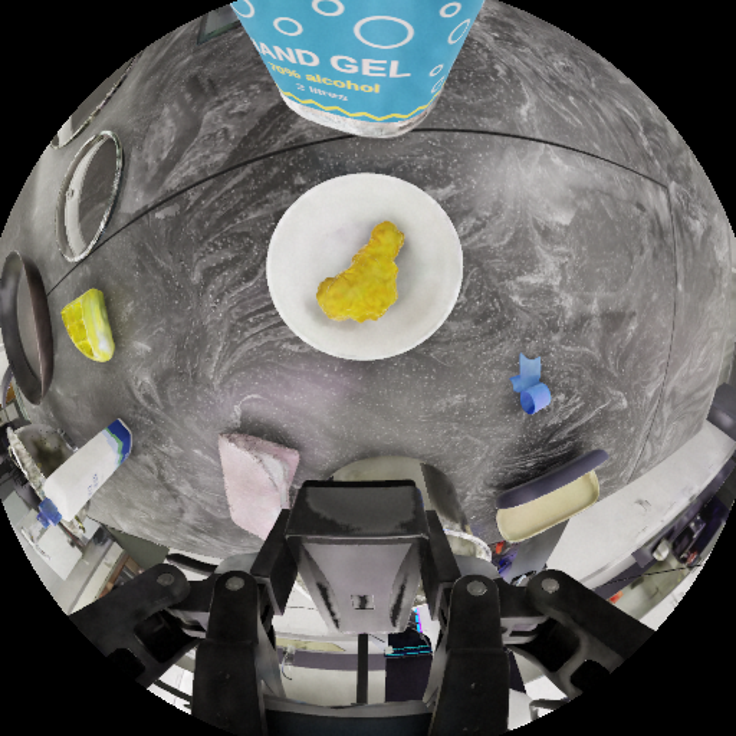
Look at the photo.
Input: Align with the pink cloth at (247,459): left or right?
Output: left
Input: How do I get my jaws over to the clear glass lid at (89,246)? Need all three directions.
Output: left by 30 cm, then up by 19 cm, then forward by 8 cm
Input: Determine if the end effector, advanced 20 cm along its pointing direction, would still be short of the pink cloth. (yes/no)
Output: no
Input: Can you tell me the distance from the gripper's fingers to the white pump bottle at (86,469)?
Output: 32 cm
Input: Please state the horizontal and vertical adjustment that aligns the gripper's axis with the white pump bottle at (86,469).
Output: left by 30 cm, then down by 5 cm
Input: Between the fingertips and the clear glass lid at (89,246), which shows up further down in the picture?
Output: the fingertips
